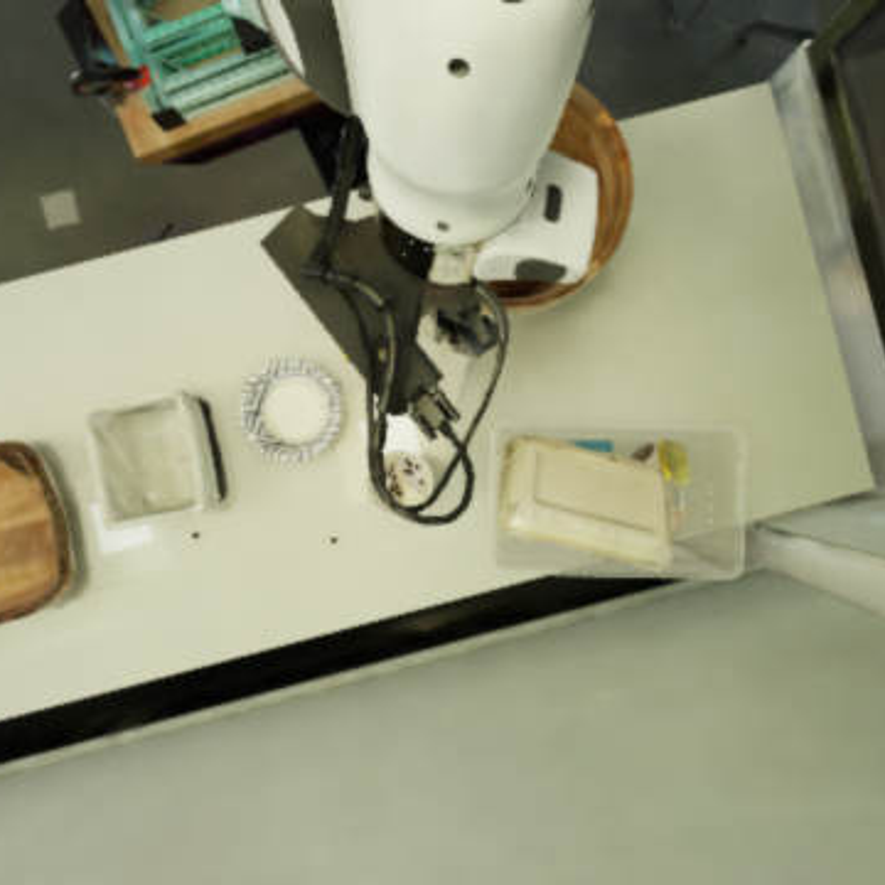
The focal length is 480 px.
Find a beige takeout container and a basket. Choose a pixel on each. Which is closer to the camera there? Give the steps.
Beige takeout container: pixel (608, 524), depth ~ 59.8 cm
Basket: pixel (131, 480), depth ~ 71.1 cm
Comparison: 59.8 < 71.1
Answer: beige takeout container
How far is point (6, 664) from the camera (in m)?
0.74
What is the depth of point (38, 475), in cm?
67.6
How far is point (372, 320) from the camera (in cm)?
28.4
